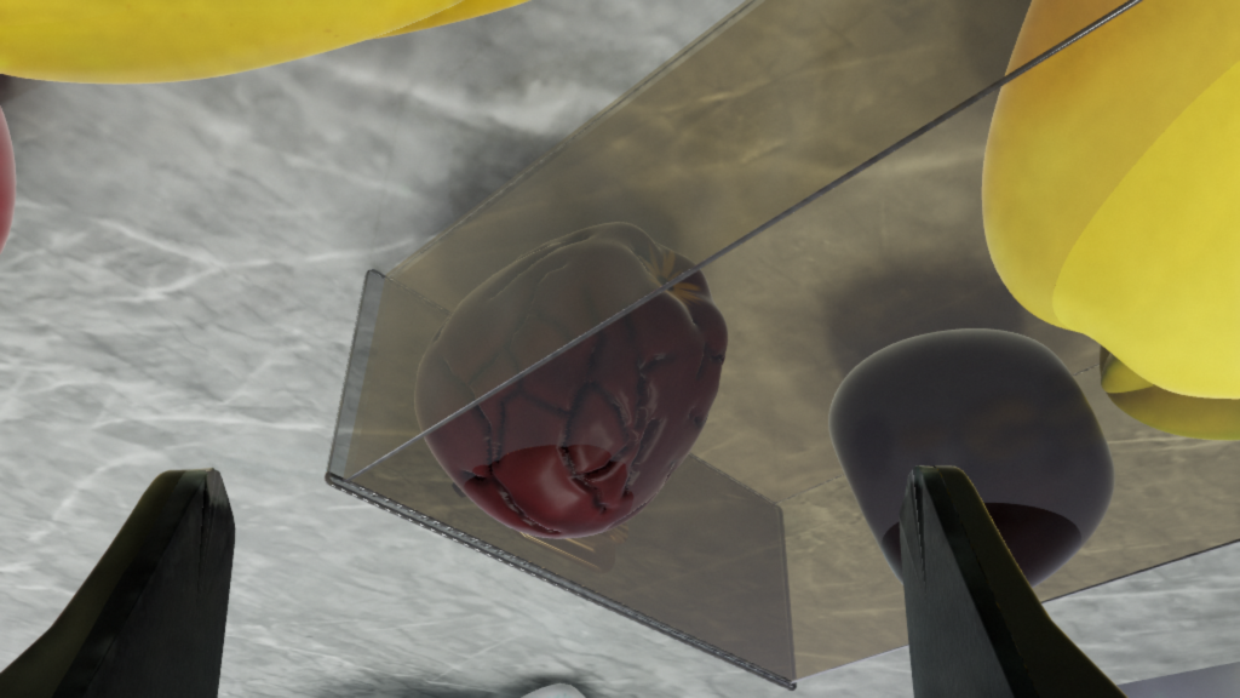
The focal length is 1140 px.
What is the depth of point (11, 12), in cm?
13.6
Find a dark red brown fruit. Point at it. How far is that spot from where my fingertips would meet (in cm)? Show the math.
Where the fingertips would meet: at (572, 563), depth: about 14.5 cm
Dark red brown fruit: at (585, 478), depth: about 23.6 cm
Ahead = object depth - fingertip depth = 23.6 - 14.5 = 9.1 cm
Right of the fingertips: about -0.1 cm
Down from the fingertips: about -0.1 cm
Distance = sqrt(ahead^2 + right^2 + down^2) = sqrt(9.1^2 + (-0.1)^2 + (-0.1)^2) = 9.1 cm
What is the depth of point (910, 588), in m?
0.14
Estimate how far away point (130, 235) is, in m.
0.27
